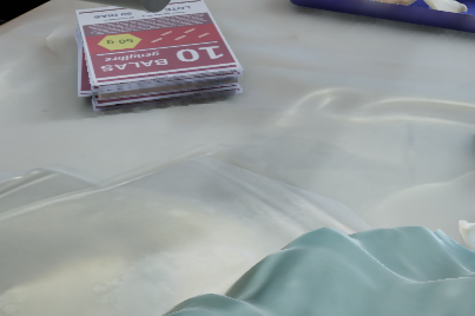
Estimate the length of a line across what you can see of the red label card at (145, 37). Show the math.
Actual size ≈ 6.7 cm
Opposite edges: (85, 45), (220, 29)
Apparent size = √((220 − 85)² + (45 − 29)²) = 136 px
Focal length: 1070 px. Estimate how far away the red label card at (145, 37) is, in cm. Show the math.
Distance = focal length × actual size / apparent size = 1070 × 6.7 / 136 = 52.7 cm
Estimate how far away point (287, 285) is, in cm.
17.2
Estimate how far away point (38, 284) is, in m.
0.36
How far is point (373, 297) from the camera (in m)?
0.18
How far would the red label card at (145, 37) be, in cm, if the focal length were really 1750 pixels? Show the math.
Distance = focal length × actual size / apparent size = 1750 × 6.7 / 136 = 86.2 cm
